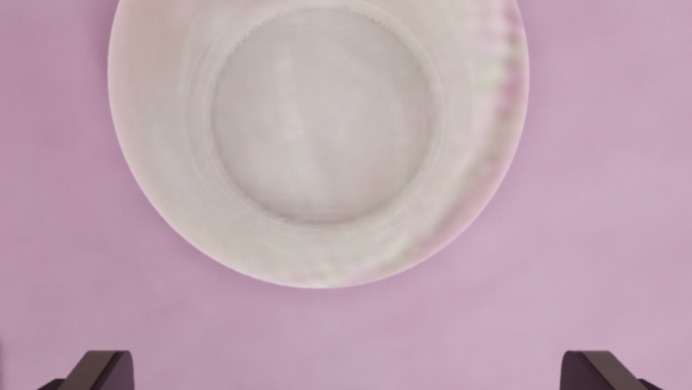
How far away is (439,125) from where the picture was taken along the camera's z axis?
0.147 meters

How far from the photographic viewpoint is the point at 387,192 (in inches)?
6.05

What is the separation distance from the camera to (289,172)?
0.151 m

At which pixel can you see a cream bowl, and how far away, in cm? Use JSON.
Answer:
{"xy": [243, 49], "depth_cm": 14.1}

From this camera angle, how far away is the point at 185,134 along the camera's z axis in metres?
0.146

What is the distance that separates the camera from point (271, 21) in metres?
0.139

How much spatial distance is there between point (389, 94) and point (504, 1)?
0.124 feet

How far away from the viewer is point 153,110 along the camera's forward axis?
14.7 cm

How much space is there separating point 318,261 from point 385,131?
3.6 cm

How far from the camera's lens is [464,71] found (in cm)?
14.6

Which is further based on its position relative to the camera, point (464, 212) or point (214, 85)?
point (464, 212)

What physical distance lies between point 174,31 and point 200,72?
0.011m

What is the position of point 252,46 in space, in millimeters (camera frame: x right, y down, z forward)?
(-20, -32, 141)

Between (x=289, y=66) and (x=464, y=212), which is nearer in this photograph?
(x=289, y=66)

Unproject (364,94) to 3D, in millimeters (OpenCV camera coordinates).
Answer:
(4, -22, 146)

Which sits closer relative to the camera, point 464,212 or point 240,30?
point 240,30

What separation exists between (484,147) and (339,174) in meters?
0.034

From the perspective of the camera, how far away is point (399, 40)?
0.466 ft
